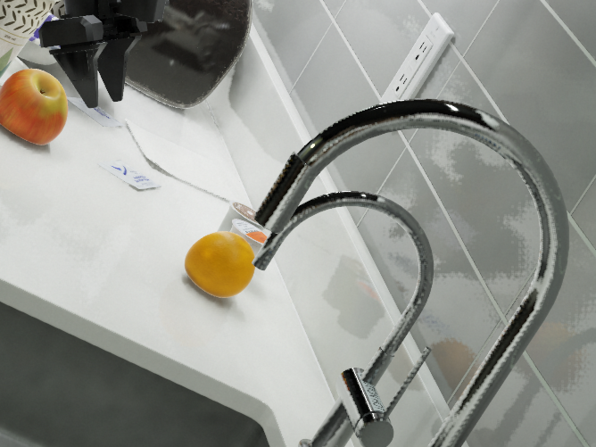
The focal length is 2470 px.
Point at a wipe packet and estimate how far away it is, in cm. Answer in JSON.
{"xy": [107, 121], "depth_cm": 274.4}
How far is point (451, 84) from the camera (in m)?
2.467
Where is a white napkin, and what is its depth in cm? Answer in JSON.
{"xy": [187, 161], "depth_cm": 278.4}
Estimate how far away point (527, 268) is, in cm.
214.1
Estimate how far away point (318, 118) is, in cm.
275.9
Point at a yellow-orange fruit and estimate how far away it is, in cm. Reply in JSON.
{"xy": [211, 262], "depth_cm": 238.4}
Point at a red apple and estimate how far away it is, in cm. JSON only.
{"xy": [23, 109], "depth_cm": 248.4}
